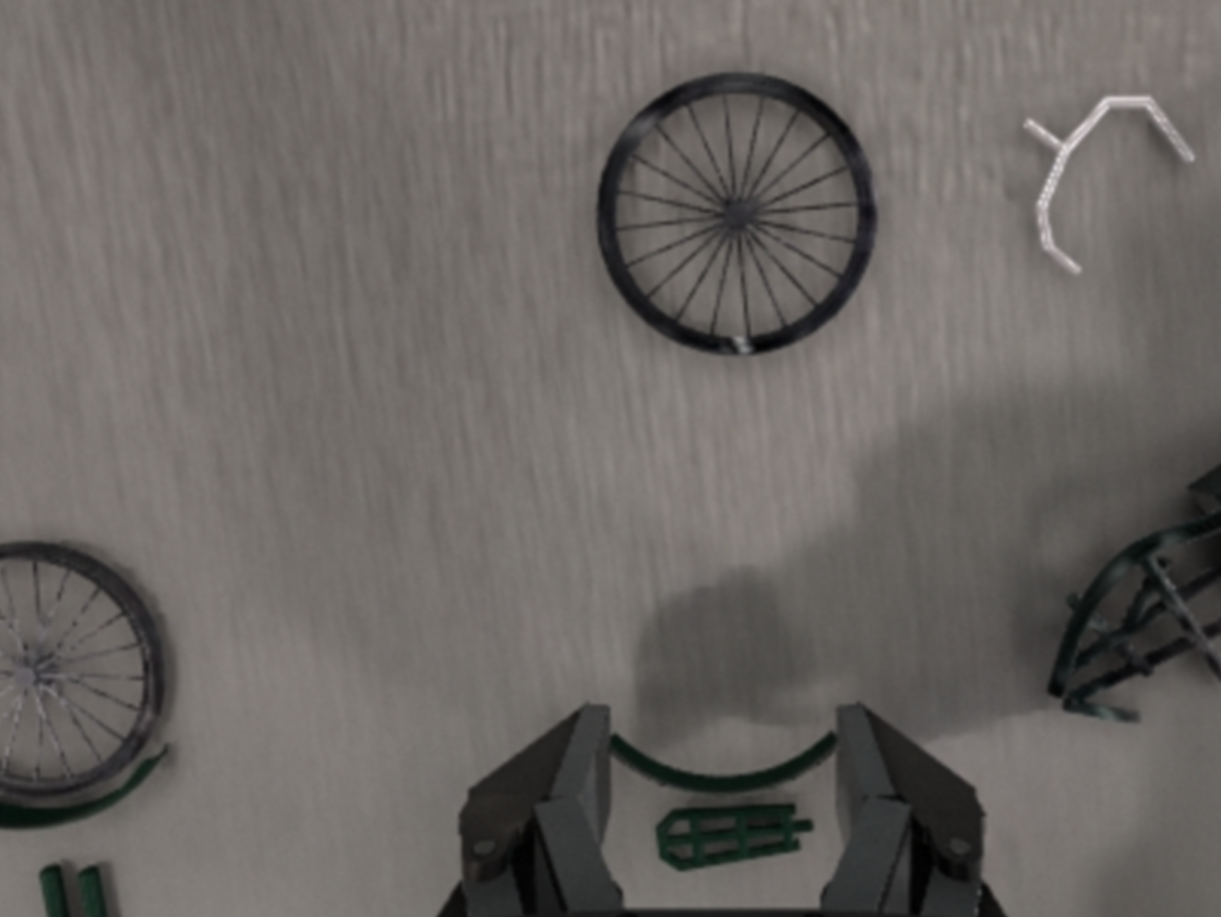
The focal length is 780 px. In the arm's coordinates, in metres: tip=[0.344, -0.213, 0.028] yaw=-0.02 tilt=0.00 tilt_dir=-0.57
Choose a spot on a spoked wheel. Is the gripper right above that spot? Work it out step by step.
Spoked wheel: pixel (104, 772)
Going straight down, the gripper lands at: (723, 721)
Error right in the image: about -0.159 m
Error up in the image: about -0.012 m
Image right, in the arm's axes = (cos(yaw), sin(yaw)) = (cos(-0.02), sin(-0.02)) = (1.000, -0.020)
Image up, in the arm's axes = (-sin(yaw), cos(yaw)) = (0.020, 1.000)
Move = error right * image right + error up * image up = -0.159 * (1.000, -0.020) + (-0.012) * (0.020, 1.000) = (-0.159, -0.009) m
New position = tip + move = (0.344, -0.213) + (-0.159, -0.009) = (0.185, -0.222) m
Length of the move = sqrt((-0.159)^2 + (-0.009)^2) = 0.159 m
Lined up (within 0.02 m)? 0.159 >= 0.02, so no
